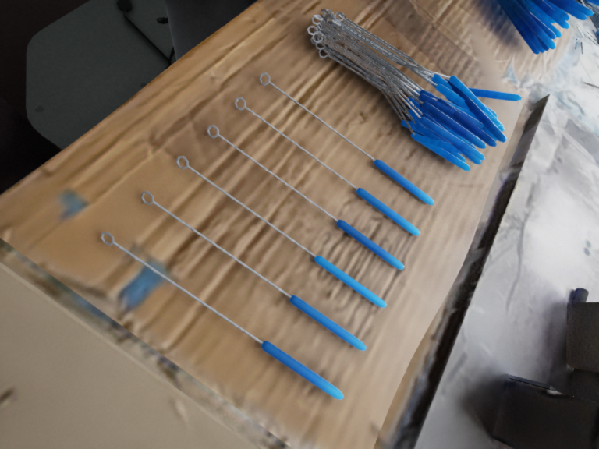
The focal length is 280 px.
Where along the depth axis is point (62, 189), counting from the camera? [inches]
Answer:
4.9 inches
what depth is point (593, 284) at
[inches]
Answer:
7.3 inches
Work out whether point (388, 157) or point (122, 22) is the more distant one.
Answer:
point (122, 22)
